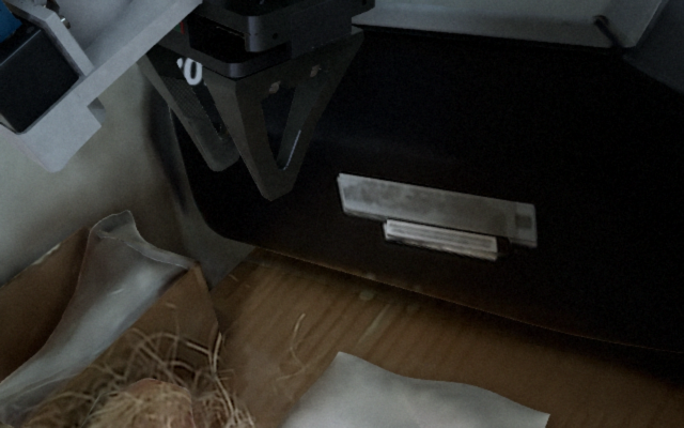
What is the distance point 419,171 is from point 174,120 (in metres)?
0.166

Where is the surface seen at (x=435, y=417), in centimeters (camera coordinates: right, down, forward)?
(4.9, 10.6, 46.9)

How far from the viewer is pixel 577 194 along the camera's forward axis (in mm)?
430

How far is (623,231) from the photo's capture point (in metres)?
0.433

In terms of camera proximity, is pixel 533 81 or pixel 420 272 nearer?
pixel 533 81

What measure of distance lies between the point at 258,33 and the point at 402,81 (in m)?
0.145

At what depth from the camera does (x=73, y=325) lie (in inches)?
19.52

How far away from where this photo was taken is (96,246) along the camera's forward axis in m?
0.531

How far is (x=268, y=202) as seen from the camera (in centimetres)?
55.3

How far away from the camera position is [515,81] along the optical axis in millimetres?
409

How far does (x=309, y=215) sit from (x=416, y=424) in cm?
14.3

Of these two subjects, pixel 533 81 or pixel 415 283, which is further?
pixel 415 283

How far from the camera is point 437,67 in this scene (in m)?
0.428

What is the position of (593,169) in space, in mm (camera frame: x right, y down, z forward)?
(117, -21, 418)

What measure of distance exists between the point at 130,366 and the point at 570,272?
0.230 m

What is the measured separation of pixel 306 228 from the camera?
55.0cm

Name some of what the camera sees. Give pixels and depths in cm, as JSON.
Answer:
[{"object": "small cardboard box", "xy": [185, 344], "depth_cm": 49.7}]

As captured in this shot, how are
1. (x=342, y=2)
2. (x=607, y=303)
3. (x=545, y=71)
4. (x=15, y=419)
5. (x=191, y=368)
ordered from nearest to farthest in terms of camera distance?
(x=342, y=2), (x=545, y=71), (x=15, y=419), (x=607, y=303), (x=191, y=368)
